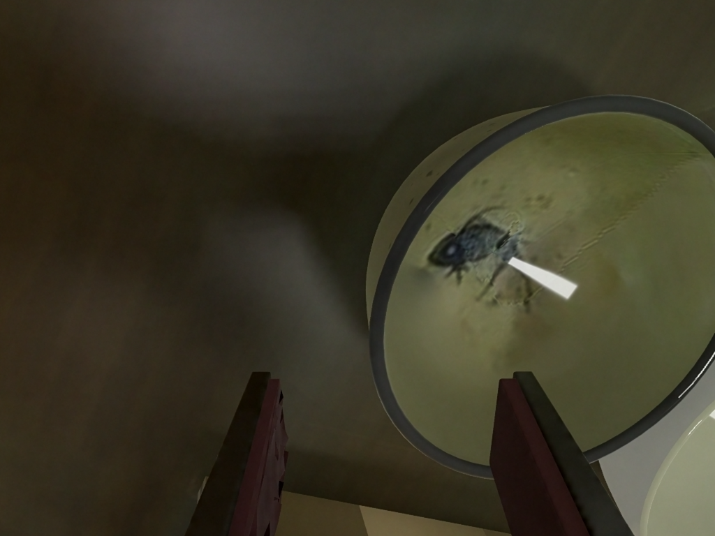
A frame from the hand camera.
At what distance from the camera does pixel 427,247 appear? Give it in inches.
6.9 inches.
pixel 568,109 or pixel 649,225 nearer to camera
Pixel 568,109.
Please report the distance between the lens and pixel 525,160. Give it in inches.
6.6 inches.
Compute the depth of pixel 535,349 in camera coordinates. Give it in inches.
7.7 inches.
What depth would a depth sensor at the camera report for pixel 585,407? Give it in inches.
7.1 inches.
